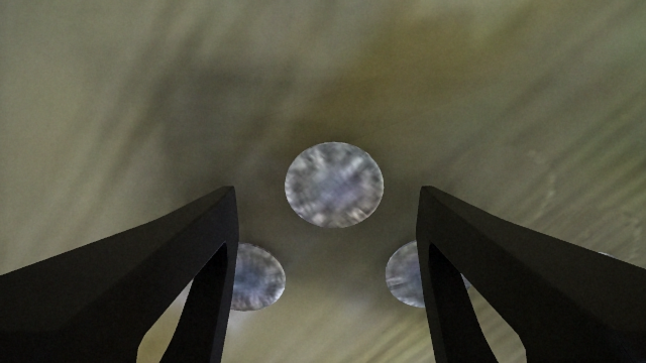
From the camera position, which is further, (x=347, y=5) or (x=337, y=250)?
(x=337, y=250)

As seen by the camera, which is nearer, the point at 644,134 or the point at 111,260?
the point at 111,260

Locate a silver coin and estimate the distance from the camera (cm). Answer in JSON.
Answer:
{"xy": [327, 194], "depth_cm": 13.2}

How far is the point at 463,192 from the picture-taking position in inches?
5.27

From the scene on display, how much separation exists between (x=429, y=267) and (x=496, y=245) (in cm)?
3.9

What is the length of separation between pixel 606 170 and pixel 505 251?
0.253ft

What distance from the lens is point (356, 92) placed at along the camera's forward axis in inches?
4.73

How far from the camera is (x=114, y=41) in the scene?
115 mm

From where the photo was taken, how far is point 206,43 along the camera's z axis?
0.377ft

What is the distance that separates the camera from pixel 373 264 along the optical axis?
0.15 metres

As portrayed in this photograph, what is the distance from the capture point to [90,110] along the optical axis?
4.88 inches

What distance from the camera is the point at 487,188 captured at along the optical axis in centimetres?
13.3

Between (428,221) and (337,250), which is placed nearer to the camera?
(428,221)

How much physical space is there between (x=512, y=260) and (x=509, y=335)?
107mm

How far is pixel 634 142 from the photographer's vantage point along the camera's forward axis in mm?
125

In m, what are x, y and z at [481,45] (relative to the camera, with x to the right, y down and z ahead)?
(0.035, -0.030, 0.114)

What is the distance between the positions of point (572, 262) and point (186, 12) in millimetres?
90

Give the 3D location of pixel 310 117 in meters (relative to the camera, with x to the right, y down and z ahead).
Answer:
(-0.003, -0.015, 0.124)
